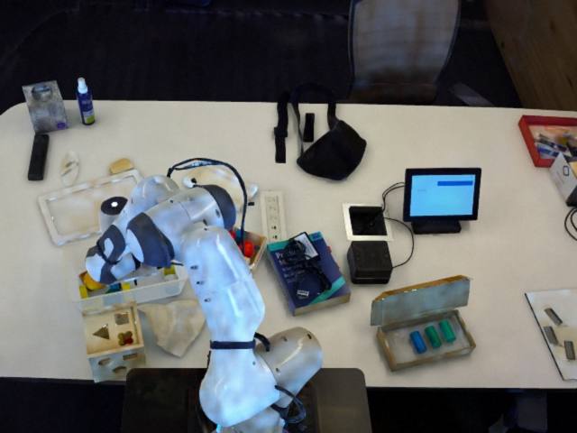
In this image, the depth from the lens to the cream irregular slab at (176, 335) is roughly 1.81 metres.
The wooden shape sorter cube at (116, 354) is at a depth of 1.65 metres.
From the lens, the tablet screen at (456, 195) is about 2.15 metres away.
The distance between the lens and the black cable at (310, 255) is 1.96 metres.
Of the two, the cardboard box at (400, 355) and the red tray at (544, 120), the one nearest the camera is the cardboard box.
